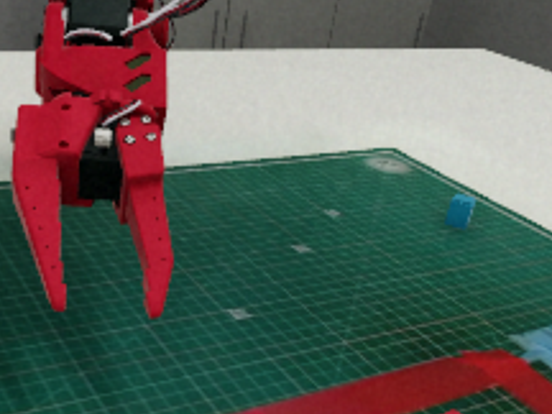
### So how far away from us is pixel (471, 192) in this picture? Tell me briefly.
Pixel (471, 192) is at a depth of 699 millimetres.

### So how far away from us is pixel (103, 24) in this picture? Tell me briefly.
Pixel (103, 24) is at a depth of 400 millimetres.

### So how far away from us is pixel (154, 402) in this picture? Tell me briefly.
Pixel (154, 402) is at a depth of 360 millimetres.

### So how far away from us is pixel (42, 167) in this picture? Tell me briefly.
Pixel (42, 167) is at a depth of 340 millimetres.

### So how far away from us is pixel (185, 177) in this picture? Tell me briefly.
Pixel (185, 177) is at a depth of 629 millimetres.

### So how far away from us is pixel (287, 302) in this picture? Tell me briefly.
Pixel (287, 302) is at a depth of 471 millimetres.

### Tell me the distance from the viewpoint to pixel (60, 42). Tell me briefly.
The distance between the lens and pixel (60, 42) is 386 millimetres.

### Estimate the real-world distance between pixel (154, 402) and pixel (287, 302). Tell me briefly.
As the crow flies, pixel (154, 402) to pixel (287, 302) is 132 millimetres.

